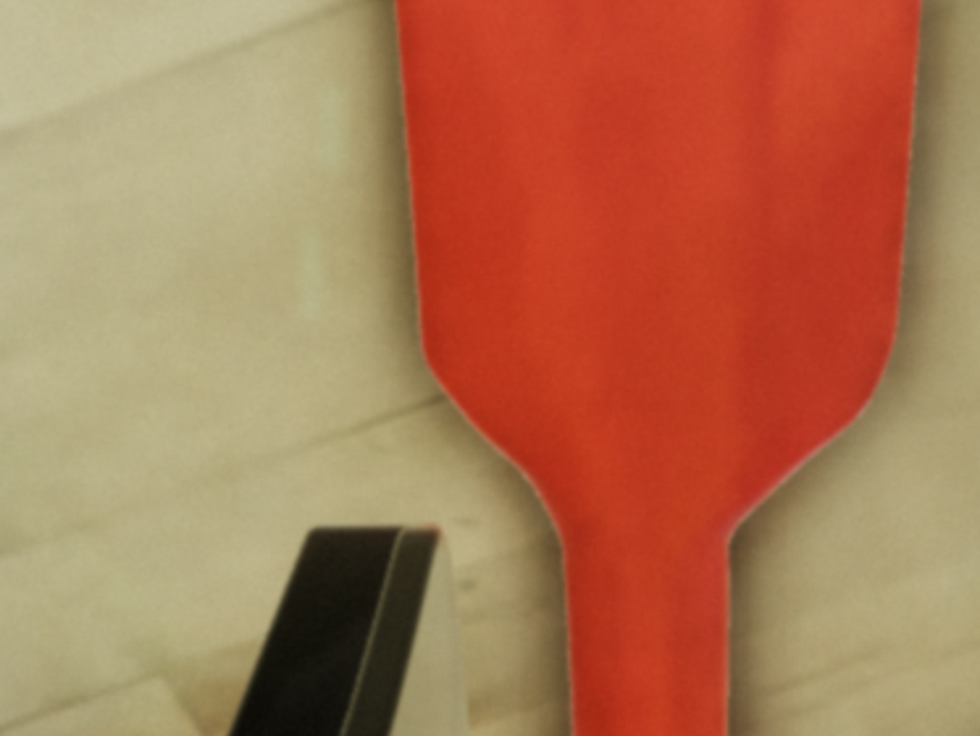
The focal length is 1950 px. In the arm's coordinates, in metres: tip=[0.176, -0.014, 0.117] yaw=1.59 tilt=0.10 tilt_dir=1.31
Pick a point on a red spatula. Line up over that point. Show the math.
Red spatula: at (574, 206)
Going straight down, the gripper lands at: (687, 13)
Offset right in the image ≈ -0.012 m
Offset up in the image ≈ -0.021 m
Image right, in the arm's axes = (cos(yaw), sin(yaw)) = (cos(1.59), sin(1.59)) = (-0.019, 1.000)
Image up, in the arm's axes = (-sin(yaw), cos(yaw)) = (-1.000, -0.019)
Move = offset right × image right + offset up × image up = -0.012 × (-0.019, 1.000) + (-0.021) × (-1.000, -0.019) = (0.021, -0.012) m
Goal = tip + move = (0.176, -0.014) + (0.021, -0.012) = (0.197, -0.026) m
Length of the move = √(0.021² + (-0.012)²) = 0.024 m
Lined up already (within 0.02 m)? 0.024 ≥ 0.02, so no
